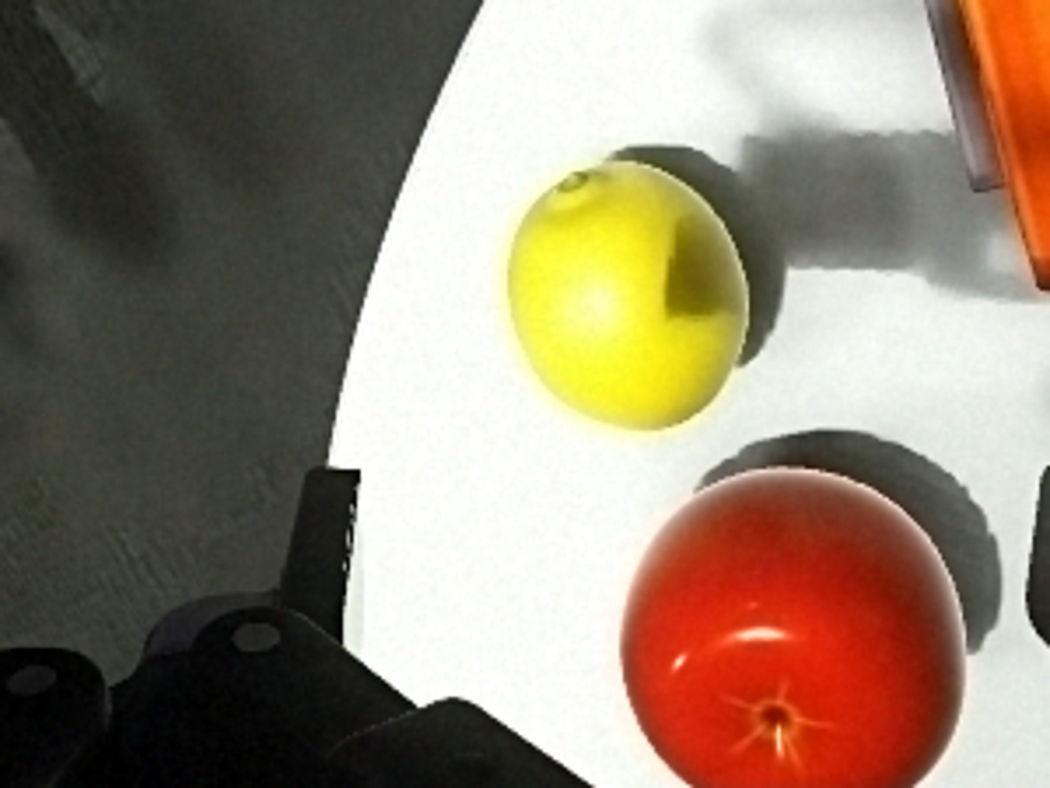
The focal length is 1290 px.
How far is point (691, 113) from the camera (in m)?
0.30
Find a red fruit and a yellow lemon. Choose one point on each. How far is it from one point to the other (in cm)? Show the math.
Red fruit: pixel (771, 604), depth ≈ 26.6 cm
Yellow lemon: pixel (621, 337), depth ≈ 27.0 cm
Offset in the image plane ≈ 6.2 cm
Depth offset = 27.0 − 26.6 = 0.4 cm
Total distance = √(offset in the image plane² + depth offset²) = √(6.2² + 0.4²) = 6.2 cm
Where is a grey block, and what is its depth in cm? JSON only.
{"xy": [953, 61], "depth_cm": 22.9}
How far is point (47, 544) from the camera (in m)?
1.46
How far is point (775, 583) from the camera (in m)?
0.27
